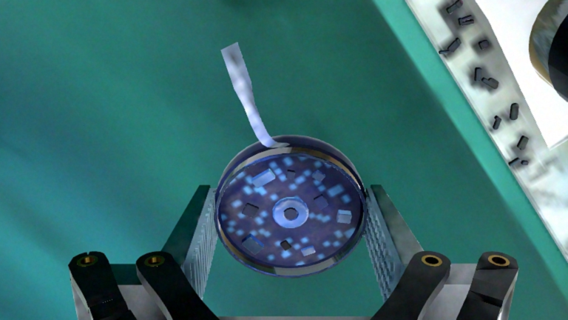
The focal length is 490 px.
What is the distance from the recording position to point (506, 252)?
334 millimetres

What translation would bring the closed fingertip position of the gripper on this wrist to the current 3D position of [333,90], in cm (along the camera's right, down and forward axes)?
(2.5, -6.0, 5.7)

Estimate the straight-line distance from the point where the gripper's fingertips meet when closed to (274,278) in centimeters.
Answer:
14.0

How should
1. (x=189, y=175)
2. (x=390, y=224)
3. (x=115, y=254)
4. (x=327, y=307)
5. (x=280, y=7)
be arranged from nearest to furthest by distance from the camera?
1. (x=390, y=224)
2. (x=280, y=7)
3. (x=189, y=175)
4. (x=115, y=254)
5. (x=327, y=307)

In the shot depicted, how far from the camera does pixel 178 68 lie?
0.890ft

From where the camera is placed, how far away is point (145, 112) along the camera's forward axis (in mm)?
284

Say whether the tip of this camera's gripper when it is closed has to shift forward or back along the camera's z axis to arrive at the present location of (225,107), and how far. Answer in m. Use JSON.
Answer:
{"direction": "forward", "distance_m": 0.062}

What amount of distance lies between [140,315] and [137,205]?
17.7 cm

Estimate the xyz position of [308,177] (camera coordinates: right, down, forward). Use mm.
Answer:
(10, 7, 201)

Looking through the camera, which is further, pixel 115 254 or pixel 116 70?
pixel 115 254

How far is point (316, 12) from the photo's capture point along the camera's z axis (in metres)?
0.256

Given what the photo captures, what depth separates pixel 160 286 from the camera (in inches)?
5.31

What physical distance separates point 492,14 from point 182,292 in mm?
200

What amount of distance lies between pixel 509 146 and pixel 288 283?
6.76 inches

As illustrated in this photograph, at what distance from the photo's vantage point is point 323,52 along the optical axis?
0.267 meters

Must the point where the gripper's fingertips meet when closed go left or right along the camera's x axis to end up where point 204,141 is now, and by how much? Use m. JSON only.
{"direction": "left", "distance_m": 0.051}

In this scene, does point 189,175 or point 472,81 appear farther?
point 189,175

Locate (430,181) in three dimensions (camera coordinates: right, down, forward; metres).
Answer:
(0.092, 0.014, 0.306)

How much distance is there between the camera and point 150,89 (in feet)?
0.909

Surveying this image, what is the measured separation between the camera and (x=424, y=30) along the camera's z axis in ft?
0.828

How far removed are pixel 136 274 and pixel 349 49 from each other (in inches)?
6.75

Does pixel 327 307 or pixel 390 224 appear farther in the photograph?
pixel 327 307

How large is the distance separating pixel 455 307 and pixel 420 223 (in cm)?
18.0

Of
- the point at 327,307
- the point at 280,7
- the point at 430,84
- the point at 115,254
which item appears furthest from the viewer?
the point at 327,307

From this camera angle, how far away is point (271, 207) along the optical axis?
0.209 metres

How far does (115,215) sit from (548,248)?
29.1 cm

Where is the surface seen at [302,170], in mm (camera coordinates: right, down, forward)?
(8, 4, 200)
